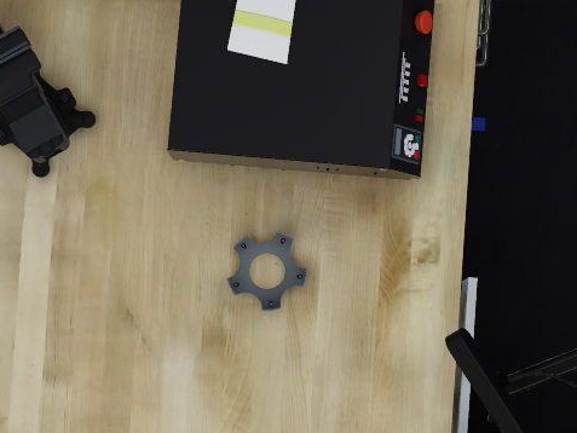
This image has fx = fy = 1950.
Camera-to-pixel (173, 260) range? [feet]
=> Approximately 9.1 feet
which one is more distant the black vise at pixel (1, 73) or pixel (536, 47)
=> Pixel (536, 47)
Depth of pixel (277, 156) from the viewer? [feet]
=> Approximately 8.6 feet
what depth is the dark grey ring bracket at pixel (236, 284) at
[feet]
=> Approximately 9.0 feet
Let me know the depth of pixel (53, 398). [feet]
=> Approximately 9.0 feet
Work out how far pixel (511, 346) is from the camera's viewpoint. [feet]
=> Approximately 11.9 feet
